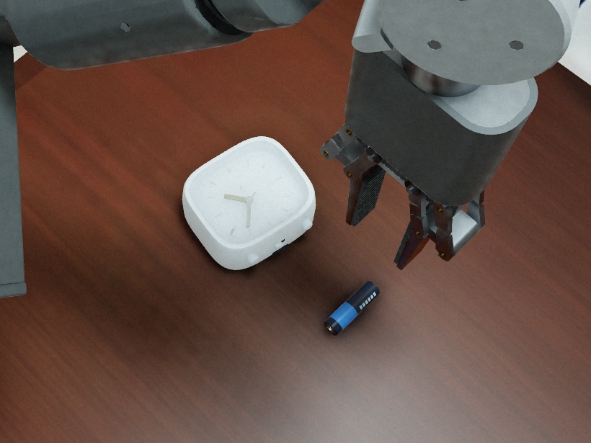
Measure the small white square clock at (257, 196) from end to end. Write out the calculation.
Physical size: about 9.6 cm
Edge pixels: (197, 237), (301, 168)
Size in the image = sqrt((301 - 197)^2 + (237 - 168)^2) = 125 px
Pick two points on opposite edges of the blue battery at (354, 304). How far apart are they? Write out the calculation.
Physical size: about 5.1 cm
Edge pixels: (327, 331), (375, 284)
Size in the image = sqrt((375 - 327)^2 + (331 - 284)^2) = 67 px
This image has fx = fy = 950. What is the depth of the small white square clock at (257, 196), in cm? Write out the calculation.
Distance from the camera = focal length * physical size / size in the image = 950 * 9.6 / 125 = 73.0 cm
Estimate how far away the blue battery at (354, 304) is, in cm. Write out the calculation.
Distance from the camera = focal length * physical size / size in the image = 950 * 5.1 / 67 = 72.3 cm
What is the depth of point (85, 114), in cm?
79.9
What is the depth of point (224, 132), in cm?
79.1
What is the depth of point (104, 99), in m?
0.804
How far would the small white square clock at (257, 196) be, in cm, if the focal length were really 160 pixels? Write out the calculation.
Distance from the camera = focal length * physical size / size in the image = 160 * 9.6 / 125 = 12.3 cm
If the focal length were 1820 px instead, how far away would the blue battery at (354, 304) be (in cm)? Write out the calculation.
Distance from the camera = focal length * physical size / size in the image = 1820 * 5.1 / 67 = 138.5 cm
